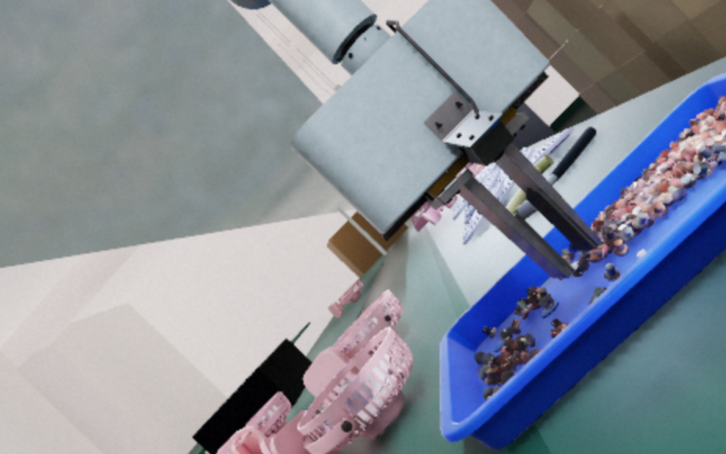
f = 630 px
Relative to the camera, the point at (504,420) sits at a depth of 39 centimeters.
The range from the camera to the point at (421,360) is 82 centimeters.
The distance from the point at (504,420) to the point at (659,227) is 21 centimeters.
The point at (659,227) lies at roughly 48 centimeters from the camera.
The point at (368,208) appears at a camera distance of 39 centimeters.
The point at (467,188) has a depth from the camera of 40 centimeters.
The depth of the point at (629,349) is 37 centimeters.
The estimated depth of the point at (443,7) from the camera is 40 centimeters.
